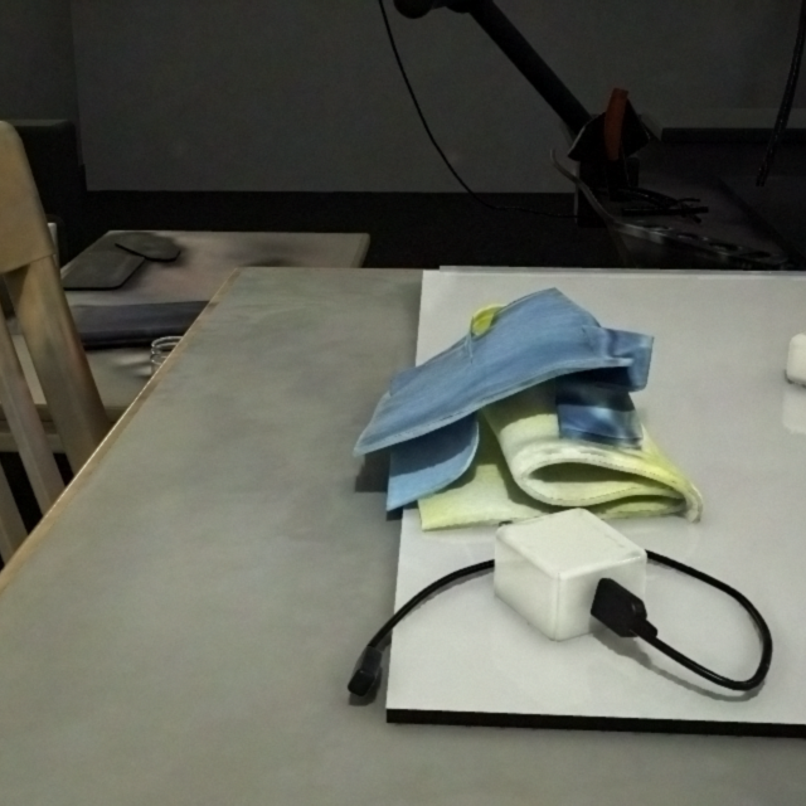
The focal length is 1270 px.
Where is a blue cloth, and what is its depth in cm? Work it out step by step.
Location: (435, 389)
Endpoints: (366, 426), (652, 352)
Apparent span = sqrt((652 - 366)^2 + (426 - 352)^2) = 295 px
Actual span ≈ 14.2 cm
Distance from the camera = focal length * actual span / apparent span = 1270 * 14.2 / 295 = 61.1 cm
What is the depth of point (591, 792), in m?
0.39
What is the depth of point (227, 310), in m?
0.91
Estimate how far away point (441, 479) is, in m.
0.57
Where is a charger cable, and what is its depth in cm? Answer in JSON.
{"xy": [692, 572], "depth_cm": 50.7}
